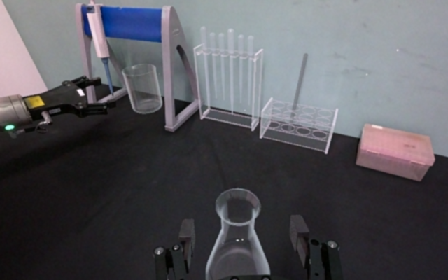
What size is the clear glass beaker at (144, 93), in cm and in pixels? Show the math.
Actual size ~ 14.5 cm
Edge pixels: (137, 64), (149, 112)
Size in the image = sqrt((149 - 137)**2 + (112 - 64)**2) = 49 px
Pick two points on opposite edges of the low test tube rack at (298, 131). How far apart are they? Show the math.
Actual size ~ 15.7 cm
Edge pixels: (261, 114), (333, 131)
Size in the image = sqrt((333 - 261)**2 + (131 - 114)**2) = 74 px
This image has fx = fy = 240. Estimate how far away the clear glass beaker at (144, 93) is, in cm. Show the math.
Depth = focal length * actual size / size in the image = 240 * 14.5 / 49 = 71.0 cm
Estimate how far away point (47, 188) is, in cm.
47.7
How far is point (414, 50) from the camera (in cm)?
44.7
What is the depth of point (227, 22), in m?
0.57
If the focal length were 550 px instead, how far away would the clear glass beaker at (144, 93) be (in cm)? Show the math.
Depth = focal length * actual size / size in the image = 550 * 14.5 / 49 = 162.8 cm
